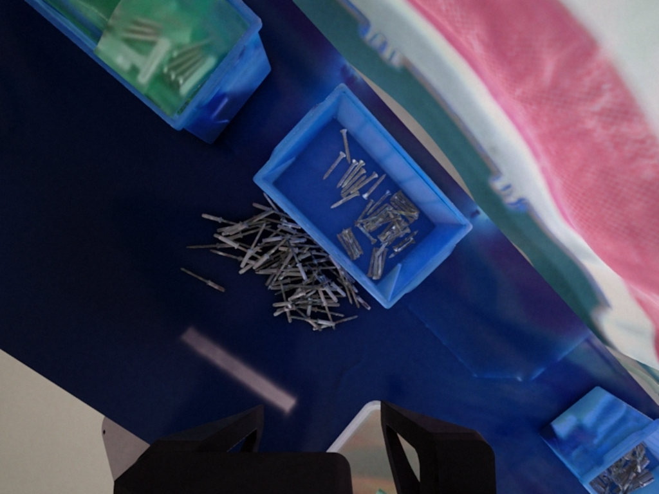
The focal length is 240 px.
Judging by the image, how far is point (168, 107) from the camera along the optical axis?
6.40 inches

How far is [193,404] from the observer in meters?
0.252

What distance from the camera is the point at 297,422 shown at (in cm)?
26.1

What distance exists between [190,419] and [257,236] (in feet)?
0.696

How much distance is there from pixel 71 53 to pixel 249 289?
9.82 inches

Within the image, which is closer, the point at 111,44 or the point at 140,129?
the point at 111,44

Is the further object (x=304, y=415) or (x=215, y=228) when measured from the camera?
(x=304, y=415)

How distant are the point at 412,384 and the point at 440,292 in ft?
0.348

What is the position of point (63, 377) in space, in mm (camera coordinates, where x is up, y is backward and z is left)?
(-131, -242, 268)

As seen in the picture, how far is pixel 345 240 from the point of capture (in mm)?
227

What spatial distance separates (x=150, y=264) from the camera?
23.0 centimetres

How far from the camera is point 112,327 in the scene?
0.237 meters

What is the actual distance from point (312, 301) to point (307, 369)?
0.244 feet

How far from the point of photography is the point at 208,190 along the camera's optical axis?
223mm

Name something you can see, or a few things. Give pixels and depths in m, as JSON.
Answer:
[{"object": "blue bin", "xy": [300, 151], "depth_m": 0.215}]

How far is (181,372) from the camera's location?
0.247 m

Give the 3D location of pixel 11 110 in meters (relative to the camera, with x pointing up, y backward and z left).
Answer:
(0.117, -0.206, 0.273)

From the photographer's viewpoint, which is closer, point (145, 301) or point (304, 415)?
point (145, 301)
